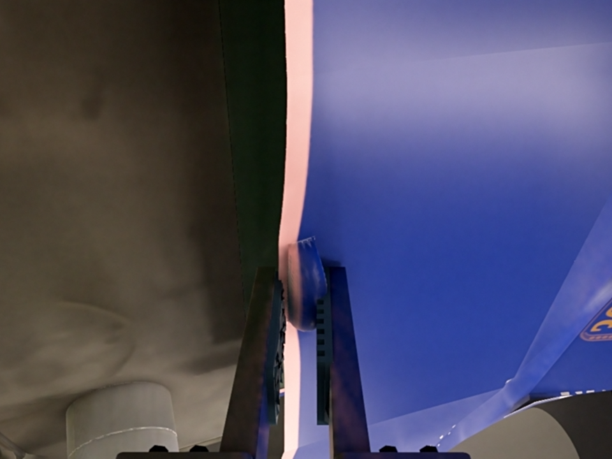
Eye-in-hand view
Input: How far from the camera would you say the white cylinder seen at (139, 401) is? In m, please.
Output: The range from the camera to the white cylinder seen at (139, 401) is 0.525 m.
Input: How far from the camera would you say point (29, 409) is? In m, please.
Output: The range from the camera to point (29, 409) is 0.517 m.
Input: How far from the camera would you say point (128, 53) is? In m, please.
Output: The range from the camera to point (128, 53) is 0.266 m.
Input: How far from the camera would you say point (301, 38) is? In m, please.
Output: The range from the camera to point (301, 38) is 0.115 m.
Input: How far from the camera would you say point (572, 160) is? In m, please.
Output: The range from the camera to point (572, 160) is 0.167 m.
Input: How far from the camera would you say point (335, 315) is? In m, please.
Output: The range from the camera to point (335, 315) is 0.145 m.
